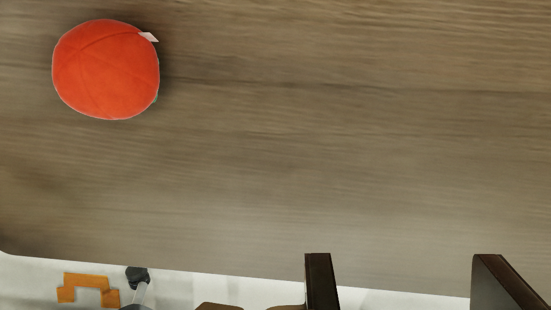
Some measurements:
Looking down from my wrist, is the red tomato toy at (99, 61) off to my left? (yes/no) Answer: yes
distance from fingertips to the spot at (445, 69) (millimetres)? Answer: 182 mm
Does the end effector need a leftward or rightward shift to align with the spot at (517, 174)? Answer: right
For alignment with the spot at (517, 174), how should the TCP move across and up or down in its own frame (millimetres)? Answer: 107 mm to the right; 16 mm down
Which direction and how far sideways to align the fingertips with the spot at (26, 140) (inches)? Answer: 7.7 in to the left
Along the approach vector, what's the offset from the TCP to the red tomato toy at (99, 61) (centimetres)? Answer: 11.7 cm
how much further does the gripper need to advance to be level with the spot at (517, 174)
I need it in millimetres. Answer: 188 mm
